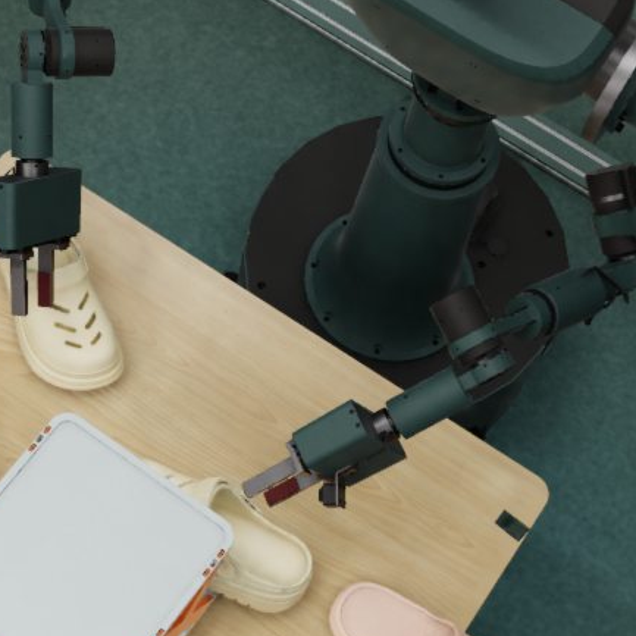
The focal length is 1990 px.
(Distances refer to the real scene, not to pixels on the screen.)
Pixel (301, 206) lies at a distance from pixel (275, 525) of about 0.7 meters.
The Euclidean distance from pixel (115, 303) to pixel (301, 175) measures 0.6 meters.
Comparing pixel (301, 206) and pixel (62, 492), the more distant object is pixel (301, 206).
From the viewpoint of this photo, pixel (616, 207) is 2.3 meters away.
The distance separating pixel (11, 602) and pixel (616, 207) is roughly 0.8 meters.
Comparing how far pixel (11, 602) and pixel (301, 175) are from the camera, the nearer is pixel (11, 602).
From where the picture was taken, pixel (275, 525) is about 2.3 meters away.
